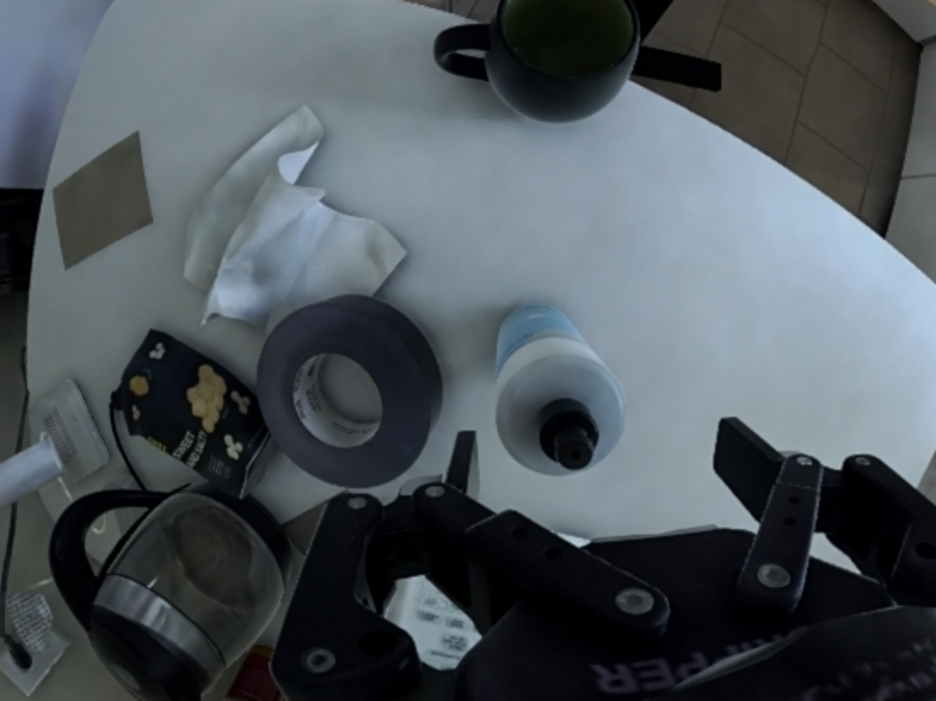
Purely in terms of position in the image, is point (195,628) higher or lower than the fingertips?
lower
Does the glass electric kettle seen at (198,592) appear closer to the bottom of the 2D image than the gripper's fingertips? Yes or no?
yes
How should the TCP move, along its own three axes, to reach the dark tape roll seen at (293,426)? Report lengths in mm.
left 206 mm, down 70 mm, forward 165 mm
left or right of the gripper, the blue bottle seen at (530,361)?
left
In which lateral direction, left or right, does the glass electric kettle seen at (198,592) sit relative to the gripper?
left
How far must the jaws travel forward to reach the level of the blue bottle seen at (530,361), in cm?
5 cm
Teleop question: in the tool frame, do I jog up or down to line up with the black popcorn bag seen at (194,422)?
down
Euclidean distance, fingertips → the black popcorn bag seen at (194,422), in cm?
35 cm
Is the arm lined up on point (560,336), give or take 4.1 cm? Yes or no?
yes
